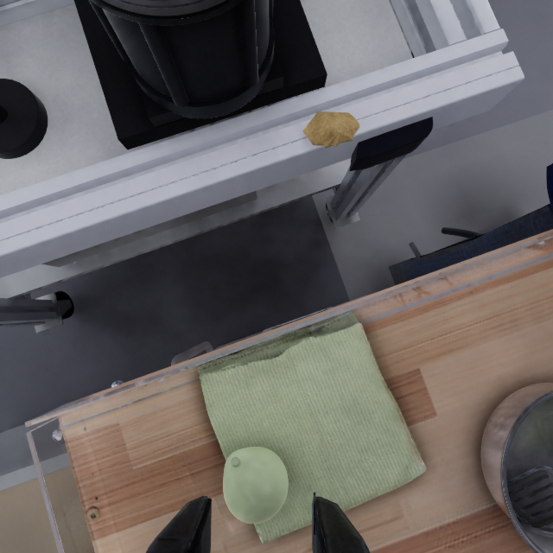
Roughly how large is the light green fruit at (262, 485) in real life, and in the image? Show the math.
True size ≈ 3.4 cm
Endpoints: (222, 485), (288, 485)
Apparent size = 288 - 222 = 66 px
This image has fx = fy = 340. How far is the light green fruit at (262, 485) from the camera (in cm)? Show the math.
Depth = focal length * true size / apparent size = 340 * 3.4 / 66 = 17.5 cm
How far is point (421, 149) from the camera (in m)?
0.78
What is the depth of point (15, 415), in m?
0.72
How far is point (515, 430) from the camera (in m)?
0.18
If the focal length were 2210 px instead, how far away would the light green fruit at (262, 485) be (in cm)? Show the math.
Depth = focal length * true size / apparent size = 2210 * 3.4 / 66 = 113.8 cm
